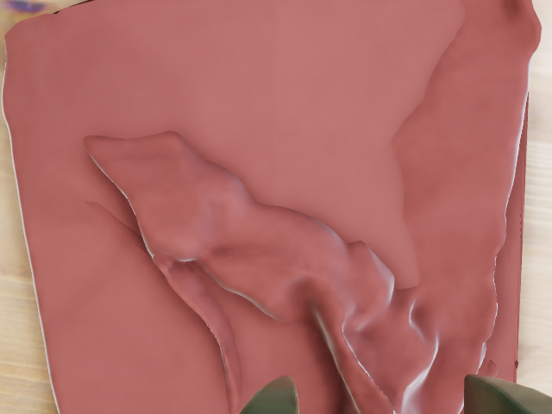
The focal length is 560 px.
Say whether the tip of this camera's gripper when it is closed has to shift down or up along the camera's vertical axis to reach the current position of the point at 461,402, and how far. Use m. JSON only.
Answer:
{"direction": "down", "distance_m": 0.042}

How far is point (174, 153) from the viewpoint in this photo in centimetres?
25.2

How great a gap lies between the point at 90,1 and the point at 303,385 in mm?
210

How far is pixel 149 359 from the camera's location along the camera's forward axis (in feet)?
0.871

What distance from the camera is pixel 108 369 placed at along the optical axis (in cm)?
26.6

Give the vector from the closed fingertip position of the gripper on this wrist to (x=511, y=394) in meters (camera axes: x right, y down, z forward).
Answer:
(0.026, -0.011, -0.021)

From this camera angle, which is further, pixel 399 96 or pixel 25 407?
pixel 25 407

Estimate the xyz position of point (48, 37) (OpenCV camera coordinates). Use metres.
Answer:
(-0.105, -0.078, 0.257)

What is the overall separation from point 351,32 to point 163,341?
171 mm

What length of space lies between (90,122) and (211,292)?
0.097m

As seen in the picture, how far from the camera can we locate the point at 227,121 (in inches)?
10.12

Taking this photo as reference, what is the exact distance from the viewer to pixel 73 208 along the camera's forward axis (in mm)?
261

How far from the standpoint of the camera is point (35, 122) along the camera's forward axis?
0.258 metres

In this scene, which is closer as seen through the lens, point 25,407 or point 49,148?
point 49,148

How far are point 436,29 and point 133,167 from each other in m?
0.156

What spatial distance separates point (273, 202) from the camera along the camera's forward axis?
0.259m

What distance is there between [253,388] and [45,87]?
6.77 inches

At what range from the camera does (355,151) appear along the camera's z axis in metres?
0.263

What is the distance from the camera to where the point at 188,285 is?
25.7 cm

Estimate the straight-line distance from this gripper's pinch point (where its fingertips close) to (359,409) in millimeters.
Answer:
105

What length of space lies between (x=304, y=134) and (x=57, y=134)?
4.52 inches

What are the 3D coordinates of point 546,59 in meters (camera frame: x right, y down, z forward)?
(0.138, -0.076, 0.284)

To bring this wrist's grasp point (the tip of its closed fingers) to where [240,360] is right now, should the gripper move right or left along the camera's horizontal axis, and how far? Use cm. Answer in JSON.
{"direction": "left", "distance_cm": 4.5}

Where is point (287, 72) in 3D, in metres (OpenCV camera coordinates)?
(0.005, -0.062, 0.257)
